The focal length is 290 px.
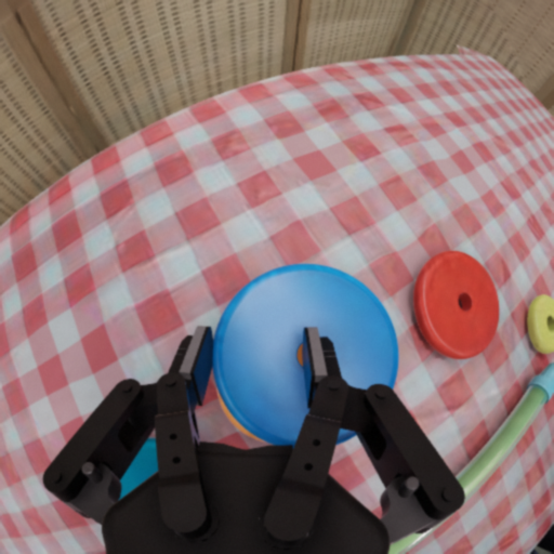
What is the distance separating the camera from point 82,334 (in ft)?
0.66

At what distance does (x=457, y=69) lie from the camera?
1.167 ft

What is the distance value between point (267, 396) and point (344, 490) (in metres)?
0.08

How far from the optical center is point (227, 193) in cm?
24.5

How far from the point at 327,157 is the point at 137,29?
0.44 meters

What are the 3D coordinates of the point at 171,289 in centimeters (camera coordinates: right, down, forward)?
(-8.3, 1.0, 21.5)

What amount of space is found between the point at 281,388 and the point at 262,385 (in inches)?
0.41

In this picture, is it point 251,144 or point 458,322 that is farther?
point 251,144

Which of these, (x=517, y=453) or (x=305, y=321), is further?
(x=517, y=453)

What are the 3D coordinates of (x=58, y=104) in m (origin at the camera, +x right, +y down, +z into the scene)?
(-0.423, -0.335, 0.371)

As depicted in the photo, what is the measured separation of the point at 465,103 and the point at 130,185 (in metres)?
0.48

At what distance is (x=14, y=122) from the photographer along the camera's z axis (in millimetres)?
344

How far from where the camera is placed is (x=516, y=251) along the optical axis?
0.25 m

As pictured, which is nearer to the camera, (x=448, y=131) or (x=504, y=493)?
(x=504, y=493)

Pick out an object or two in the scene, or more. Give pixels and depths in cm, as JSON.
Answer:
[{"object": "green toy water pump", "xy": [493, 458], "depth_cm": 16.1}, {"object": "red disc", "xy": [442, 317], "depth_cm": 20.6}]

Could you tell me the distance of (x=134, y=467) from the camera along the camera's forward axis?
160 mm

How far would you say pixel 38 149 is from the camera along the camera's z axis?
43.6cm

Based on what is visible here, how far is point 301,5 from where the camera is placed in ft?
1.33
